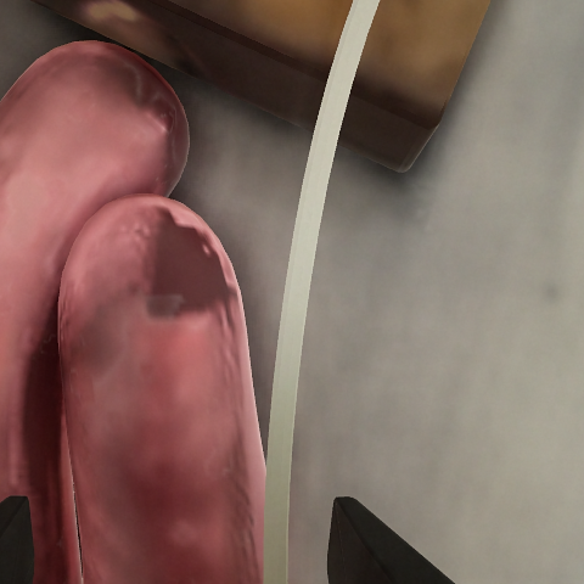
Input: The point at (16, 385) relative to the end effector axis, up/down, as seen from the wrist camera, in m?
Output: up by 0.011 meters
Input: How far past the fingertips, in the pointing direction, is the point at (448, 492)?
Options: 0.080 meters | 0.052 meters | 0.123 meters | 0.034 meters
Output: 0.034 meters
Input: Measured only along the gripper's pointing direction, how far away from the fingertips is the point at (16, 385)?
Options: 0.024 meters | 0.051 meters | 0.035 meters
Output: 0.024 meters
Input: Checking alignment with the point at (16, 385): does the arm go left or right?
Options: left | right
Output: left
Input: The point at (448, 492): left or right of the hand?
Options: left | right
Output: right
